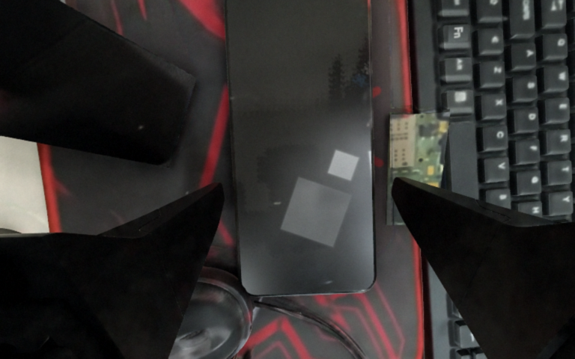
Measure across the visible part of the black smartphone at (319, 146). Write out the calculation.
Real size ≈ 7.6 cm
Endpoints: (231, 148), (373, 145)
Size in the image = √((373 − 231)² + (148 − 145)²) = 142 px
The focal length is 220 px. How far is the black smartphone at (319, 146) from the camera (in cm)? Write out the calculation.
Depth = focal length × real size ÷ size in the image = 220 × 7.6 ÷ 142 = 11.8 cm
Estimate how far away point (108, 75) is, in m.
0.092
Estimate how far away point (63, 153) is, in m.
0.121
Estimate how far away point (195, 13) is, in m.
0.121
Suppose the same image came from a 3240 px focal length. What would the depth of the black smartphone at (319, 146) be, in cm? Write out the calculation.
Depth = focal length × real size ÷ size in the image = 3240 × 7.6 ÷ 142 = 173.4 cm
